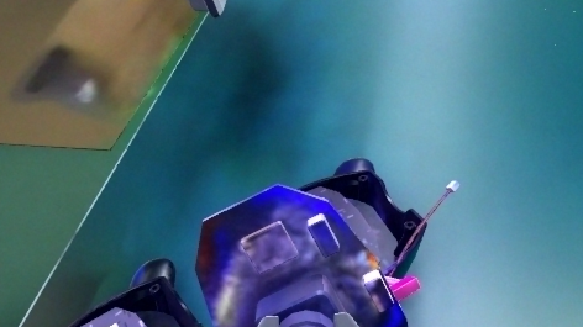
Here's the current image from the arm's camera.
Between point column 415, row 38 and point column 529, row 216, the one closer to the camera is point column 529, row 216.
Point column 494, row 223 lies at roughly eleven inches from the camera.
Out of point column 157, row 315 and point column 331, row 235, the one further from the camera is point column 157, row 315.
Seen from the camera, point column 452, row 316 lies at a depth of ten inches.
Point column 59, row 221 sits fifty-six inches from the camera.
